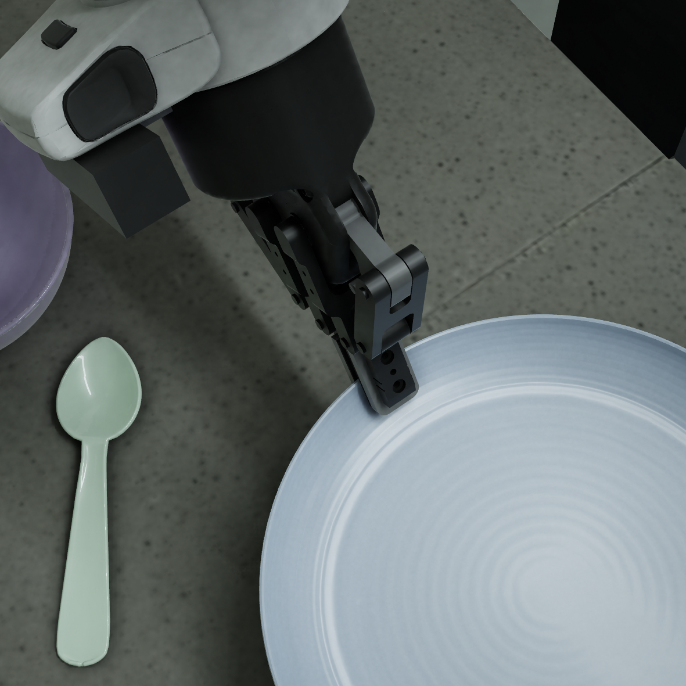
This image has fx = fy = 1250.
Need to know the nearer one: the point at (369, 264) or the light green spoon seen at (111, 407).
the point at (369, 264)

I want to know how far the point at (129, 79) is from the camera. [centimetres]
40.4 centimetres

What distance separates the point at (67, 665) from the camera (centimetres)?
56.3 centimetres

Measure the straight-line distance from the point at (96, 320) to the light green spoon seen at (111, 407). [centimetres]
5.1 centimetres

Determine whether the point at (394, 77) is located at a distance greater than 170 centimetres from the camera. Write 1 for yes and 0 for no.
0

Tell me the distance from the viewpoint to the point at (94, 264). [centimetres]
65.1 centimetres

